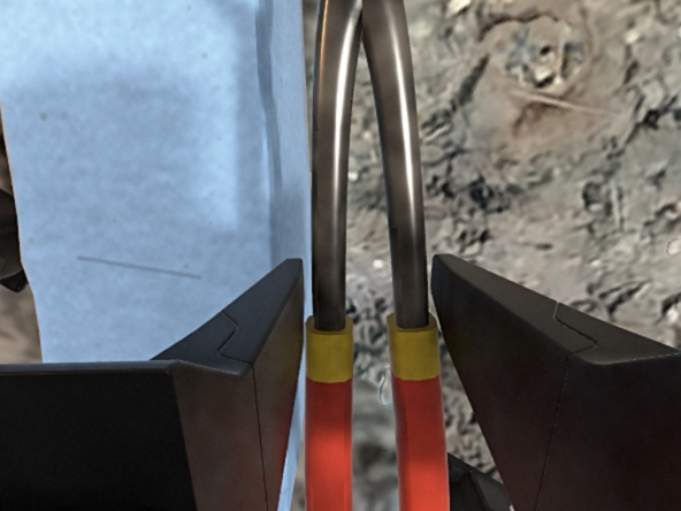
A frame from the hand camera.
Along the approach direction, how far is the spot at (27, 204) past the fingertips? -> 57 mm forward.
sideways move needed to align with the spot at (27, 204)? -> Roughly 120 mm left.
